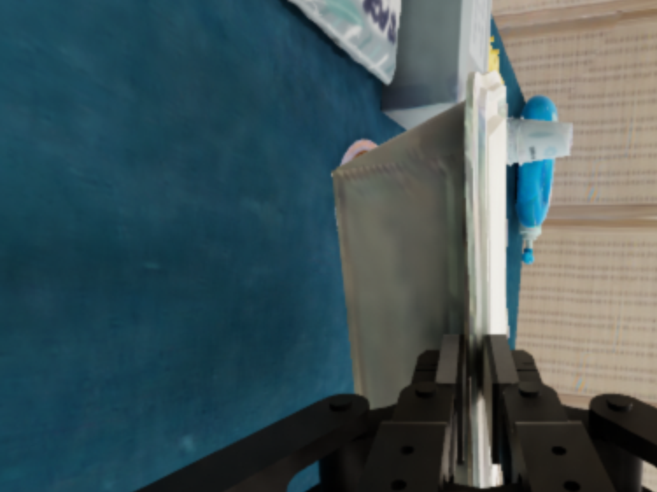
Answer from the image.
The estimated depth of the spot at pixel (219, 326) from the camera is 25.7 cm.
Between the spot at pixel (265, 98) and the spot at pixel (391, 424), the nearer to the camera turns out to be the spot at pixel (391, 424).
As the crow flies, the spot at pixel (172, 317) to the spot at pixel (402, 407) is 15.1 cm.
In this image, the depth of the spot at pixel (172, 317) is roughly 23.3 cm.
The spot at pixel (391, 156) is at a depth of 15.7 cm.
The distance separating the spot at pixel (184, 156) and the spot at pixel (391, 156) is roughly 11.2 cm.
